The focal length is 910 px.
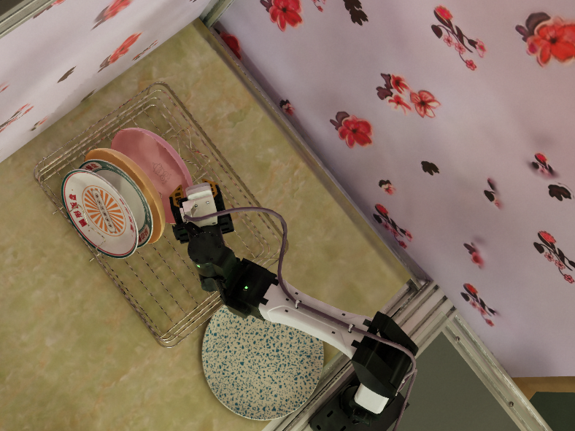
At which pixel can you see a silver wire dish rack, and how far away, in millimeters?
[45,171], 1626 millimeters

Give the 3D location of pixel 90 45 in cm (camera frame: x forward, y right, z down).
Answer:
(132.7, -28.9, -24.9)

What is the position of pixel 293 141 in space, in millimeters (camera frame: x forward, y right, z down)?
(1882, 13, -153)

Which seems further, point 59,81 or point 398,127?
point 398,127

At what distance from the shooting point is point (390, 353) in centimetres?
144.3

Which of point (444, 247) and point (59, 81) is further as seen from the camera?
point (444, 247)

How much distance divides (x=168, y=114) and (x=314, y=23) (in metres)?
0.35

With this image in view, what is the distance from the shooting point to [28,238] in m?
1.65

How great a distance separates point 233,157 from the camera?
182.6 cm

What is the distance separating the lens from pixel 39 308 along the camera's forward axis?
5.367ft

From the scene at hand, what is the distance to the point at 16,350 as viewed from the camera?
1.61 m

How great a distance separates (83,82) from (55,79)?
0.19 m

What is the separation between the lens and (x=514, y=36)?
1.32 m

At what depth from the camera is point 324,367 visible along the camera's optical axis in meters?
1.84

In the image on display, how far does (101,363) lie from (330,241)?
0.52 metres

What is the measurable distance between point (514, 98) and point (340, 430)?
2.485 ft

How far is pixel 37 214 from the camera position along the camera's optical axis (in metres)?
1.66

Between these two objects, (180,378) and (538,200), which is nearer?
(538,200)
